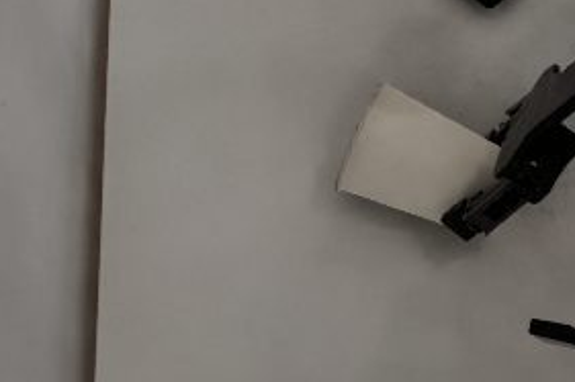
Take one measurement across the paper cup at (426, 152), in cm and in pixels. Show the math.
Actual size ≈ 5.8 cm
Edge pixels: (399, 209), (445, 116)
Size in the image = sqrt((445 - 399)^2 + (209 - 116)^2) = 104 px
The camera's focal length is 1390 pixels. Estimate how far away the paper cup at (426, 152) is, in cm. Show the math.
Depth = focal length * actual size / size in the image = 1390 * 5.8 / 104 = 77.5 cm
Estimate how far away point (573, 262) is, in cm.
78.1
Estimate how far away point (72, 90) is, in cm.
85.9
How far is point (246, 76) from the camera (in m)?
0.866
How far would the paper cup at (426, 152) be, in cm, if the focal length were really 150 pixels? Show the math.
Depth = focal length * actual size / size in the image = 150 * 5.8 / 104 = 8.4 cm
